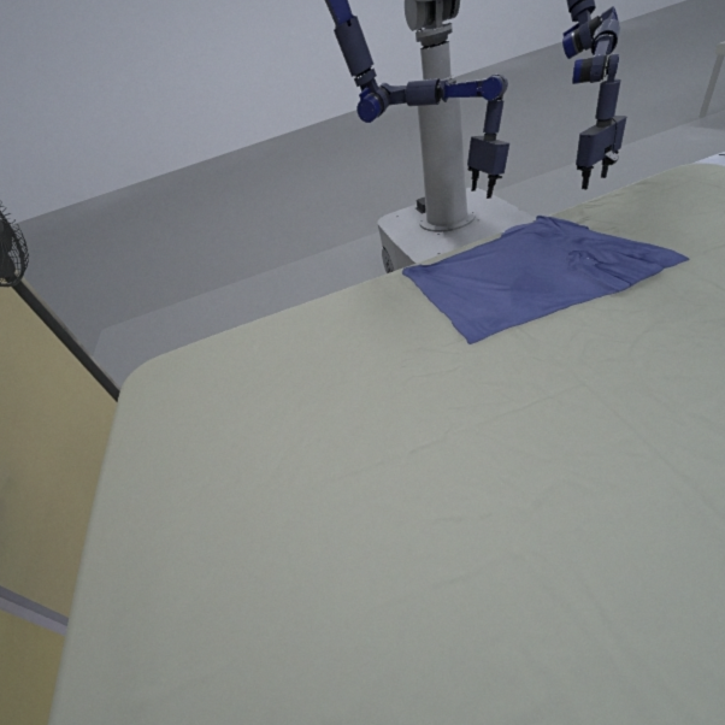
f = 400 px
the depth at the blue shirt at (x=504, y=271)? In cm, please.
113.9 centimetres.
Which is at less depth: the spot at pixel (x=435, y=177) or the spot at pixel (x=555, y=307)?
The spot at pixel (x=555, y=307).
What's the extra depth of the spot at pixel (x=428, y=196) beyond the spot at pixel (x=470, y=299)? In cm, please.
64.0 centimetres.
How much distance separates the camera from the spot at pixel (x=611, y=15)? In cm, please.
117.7 centimetres.
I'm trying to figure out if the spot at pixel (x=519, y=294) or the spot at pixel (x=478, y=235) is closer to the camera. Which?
The spot at pixel (x=519, y=294).
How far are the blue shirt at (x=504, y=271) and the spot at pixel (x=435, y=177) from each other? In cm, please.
70.9 centimetres.
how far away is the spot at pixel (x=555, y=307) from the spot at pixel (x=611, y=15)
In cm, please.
93.4 centimetres.
